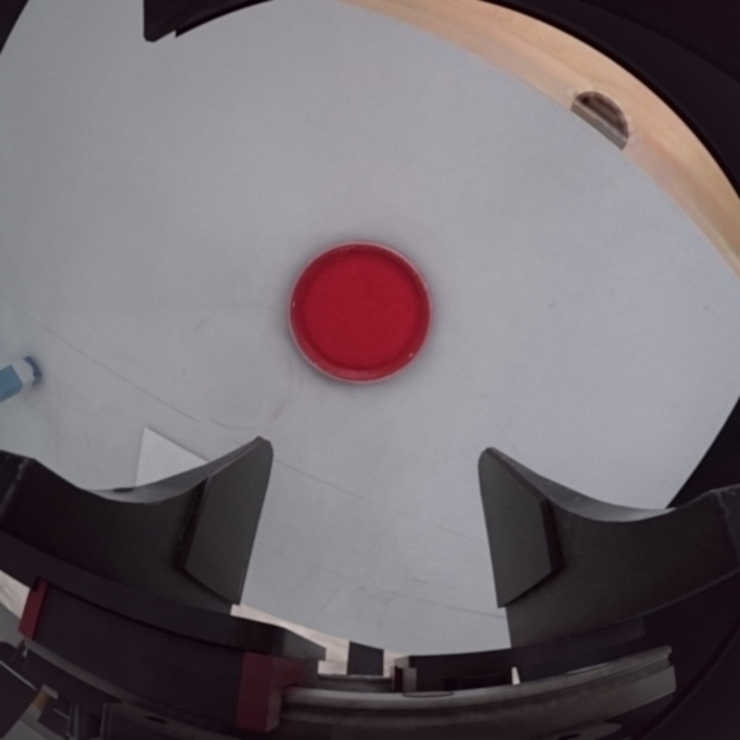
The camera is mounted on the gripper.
[request] How far does the point at [457, 183] sit from the gripper fingertips? Round it. Tell me briefly.
[reply] Something like 0.15 meters.
[request] What is the depth value of the point at [532, 111]? Round it. Tell me briefly.
[reply] Depth: 0.17 meters.
[request] Work out how far left or right the point at [532, 111] is from the claw. Round it. Tell me briefly.
[reply] Should be 0.09 meters right.
[request] Horizontal alignment with the point at [413, 257] requires moving which way, left or right? Tell me briefly.
[reply] Right.
